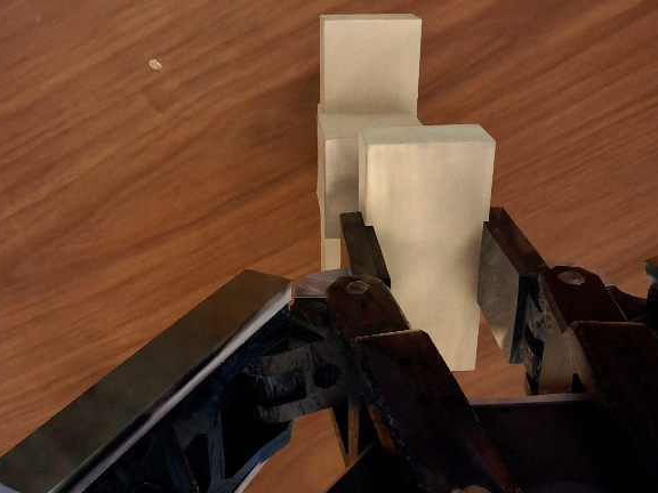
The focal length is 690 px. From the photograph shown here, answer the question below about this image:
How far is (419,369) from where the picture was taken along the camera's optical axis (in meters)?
0.096

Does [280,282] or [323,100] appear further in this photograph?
[323,100]

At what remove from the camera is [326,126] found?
0.197 metres

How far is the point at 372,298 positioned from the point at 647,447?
2.06 inches

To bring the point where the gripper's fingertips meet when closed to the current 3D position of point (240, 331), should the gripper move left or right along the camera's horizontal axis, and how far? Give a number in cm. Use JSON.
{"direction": "left", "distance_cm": 3.6}

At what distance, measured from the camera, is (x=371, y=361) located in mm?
98

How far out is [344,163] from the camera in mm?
188

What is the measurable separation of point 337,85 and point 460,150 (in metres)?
0.068

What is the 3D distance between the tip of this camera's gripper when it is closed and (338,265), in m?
0.064

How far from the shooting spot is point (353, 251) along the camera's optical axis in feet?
0.477

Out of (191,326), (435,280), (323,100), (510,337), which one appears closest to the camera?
(191,326)

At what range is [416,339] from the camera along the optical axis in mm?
102

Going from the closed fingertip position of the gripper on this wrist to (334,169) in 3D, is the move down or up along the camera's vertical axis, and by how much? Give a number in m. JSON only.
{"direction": "up", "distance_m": 0.021}

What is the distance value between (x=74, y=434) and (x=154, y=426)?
0.011 metres

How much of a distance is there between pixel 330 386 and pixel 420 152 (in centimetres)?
5.6

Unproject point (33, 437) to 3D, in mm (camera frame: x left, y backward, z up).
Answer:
(36, -83, -23)

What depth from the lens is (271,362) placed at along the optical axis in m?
0.117

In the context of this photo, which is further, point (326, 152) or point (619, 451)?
point (326, 152)

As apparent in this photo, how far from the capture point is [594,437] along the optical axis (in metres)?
0.092

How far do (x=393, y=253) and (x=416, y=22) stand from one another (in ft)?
0.261

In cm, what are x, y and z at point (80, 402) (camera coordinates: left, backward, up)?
(3.2, -8.9, -2.0)

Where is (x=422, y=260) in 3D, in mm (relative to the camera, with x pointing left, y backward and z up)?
(-22, -162, -3)

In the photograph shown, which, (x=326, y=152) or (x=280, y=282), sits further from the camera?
(x=326, y=152)

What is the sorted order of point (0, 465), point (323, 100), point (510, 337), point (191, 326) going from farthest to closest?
point (323, 100), point (510, 337), point (191, 326), point (0, 465)

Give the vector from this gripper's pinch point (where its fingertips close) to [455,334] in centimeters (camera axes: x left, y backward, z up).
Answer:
(-0.9, 0.1, -2.2)

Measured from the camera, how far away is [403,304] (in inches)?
6.57
